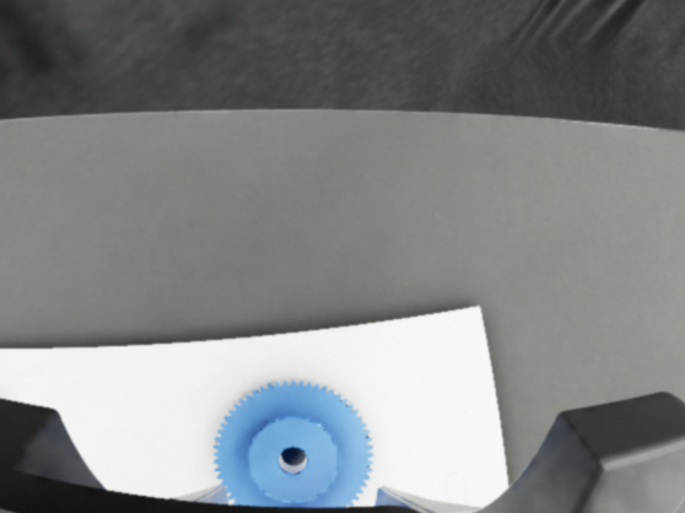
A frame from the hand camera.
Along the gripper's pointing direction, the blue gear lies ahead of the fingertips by 25 mm.
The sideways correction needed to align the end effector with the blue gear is 8 mm to the right.
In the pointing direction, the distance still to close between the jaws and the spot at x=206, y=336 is 75 mm.
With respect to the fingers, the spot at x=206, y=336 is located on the left.
